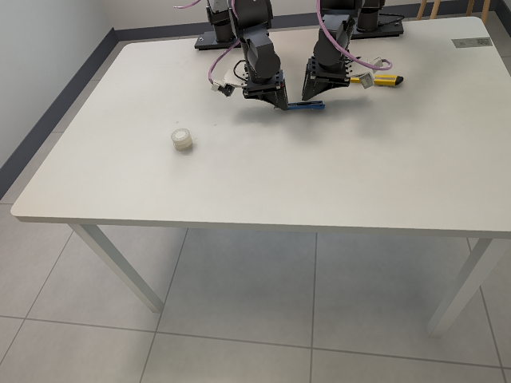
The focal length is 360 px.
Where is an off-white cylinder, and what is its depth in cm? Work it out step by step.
Pixel: (173, 138)
Edge pixels: (172, 140), (189, 132)
Size in the image = √((189 − 172)² + (140 − 132)²) = 19 px
Actual size ≈ 4.7 cm
Depth = focal length × actual size ÷ size in the image = 360 × 4.7 ÷ 19 = 89.1 cm
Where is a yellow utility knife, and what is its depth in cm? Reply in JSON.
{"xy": [382, 79], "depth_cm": 93.9}
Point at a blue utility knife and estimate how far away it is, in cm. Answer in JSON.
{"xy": [291, 105], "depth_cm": 92.8}
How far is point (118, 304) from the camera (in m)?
1.488
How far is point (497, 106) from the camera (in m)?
0.834
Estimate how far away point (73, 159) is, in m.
0.945
